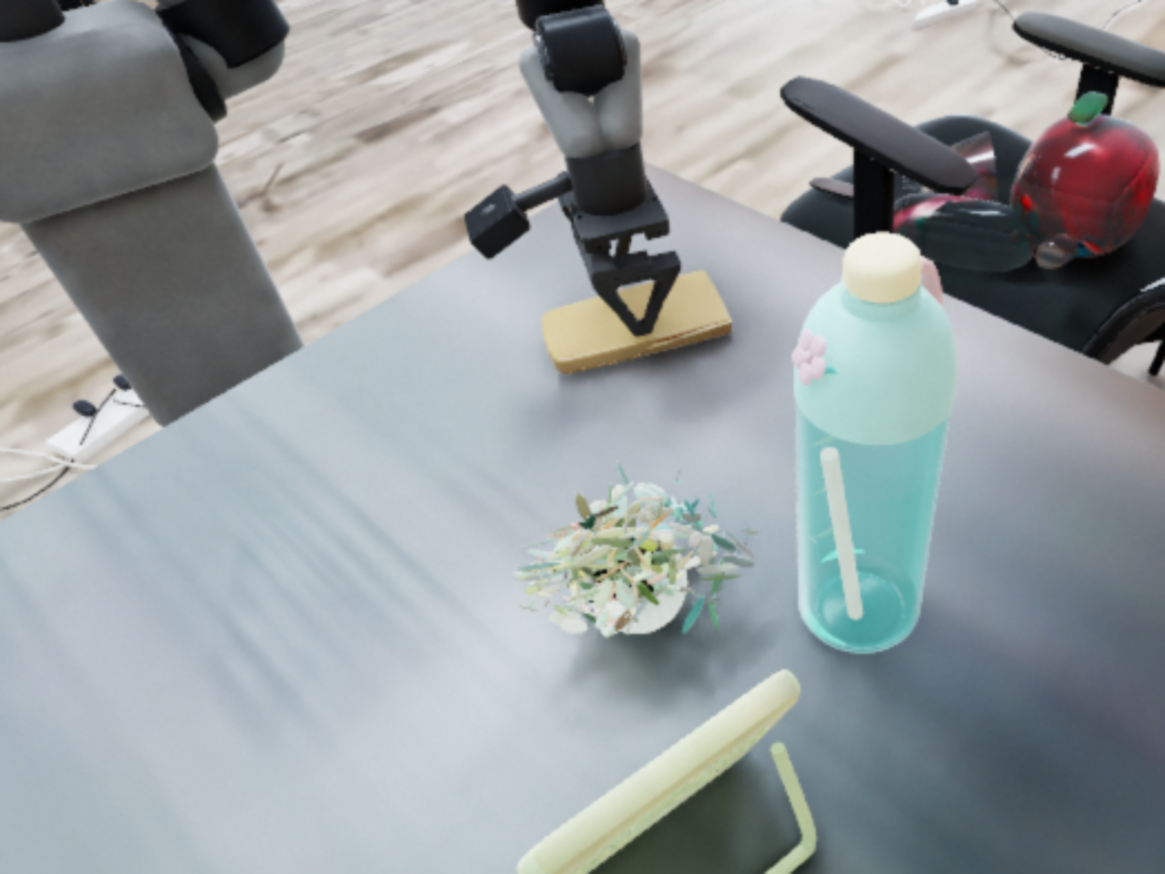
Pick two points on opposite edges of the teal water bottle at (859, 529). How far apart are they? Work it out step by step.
Physical size ≈ 7.4 cm
Edge pixels: (796, 526), (931, 534)
Apparent size = √((931 − 796)² + (534 − 526)²) = 135 px
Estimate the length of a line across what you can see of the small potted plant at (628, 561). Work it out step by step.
Physical size ≈ 12.0 cm
Edge pixels: (560, 626), (697, 498)
Apparent size = √((697 − 560)² + (626 − 498)²) = 187 px
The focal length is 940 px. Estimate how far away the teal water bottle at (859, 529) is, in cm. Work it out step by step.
Distance from the camera = focal length × physical size / apparent size = 940 × 7.4 / 135 = 51.5 cm
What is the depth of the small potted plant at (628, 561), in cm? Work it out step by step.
Distance from the camera = focal length × physical size / apparent size = 940 × 12.0 / 187 = 60.3 cm
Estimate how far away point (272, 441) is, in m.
0.74
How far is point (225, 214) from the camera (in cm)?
91.1
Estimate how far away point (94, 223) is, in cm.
85.3
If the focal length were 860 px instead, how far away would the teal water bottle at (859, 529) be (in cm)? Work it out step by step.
Distance from the camera = focal length × physical size / apparent size = 860 × 7.4 / 135 = 47.1 cm
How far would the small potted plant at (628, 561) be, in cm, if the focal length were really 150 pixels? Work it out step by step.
Distance from the camera = focal length × physical size / apparent size = 150 × 12.0 / 187 = 9.6 cm
